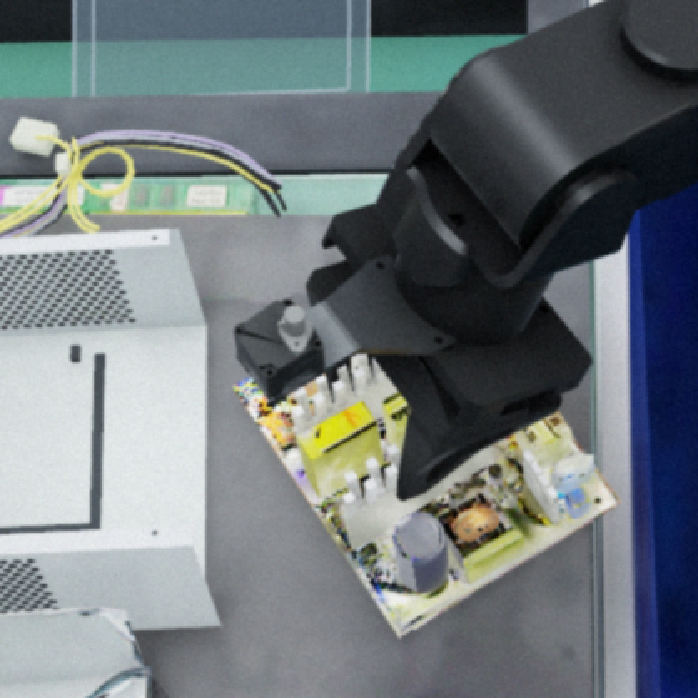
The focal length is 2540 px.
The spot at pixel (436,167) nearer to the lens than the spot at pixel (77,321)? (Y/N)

Y

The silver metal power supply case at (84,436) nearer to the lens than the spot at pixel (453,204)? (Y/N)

N

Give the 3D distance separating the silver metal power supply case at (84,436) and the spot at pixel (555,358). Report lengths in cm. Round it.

23 centimeters

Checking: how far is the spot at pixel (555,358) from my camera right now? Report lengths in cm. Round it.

99 centimeters

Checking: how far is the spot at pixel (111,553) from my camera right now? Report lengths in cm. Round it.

99 centimeters

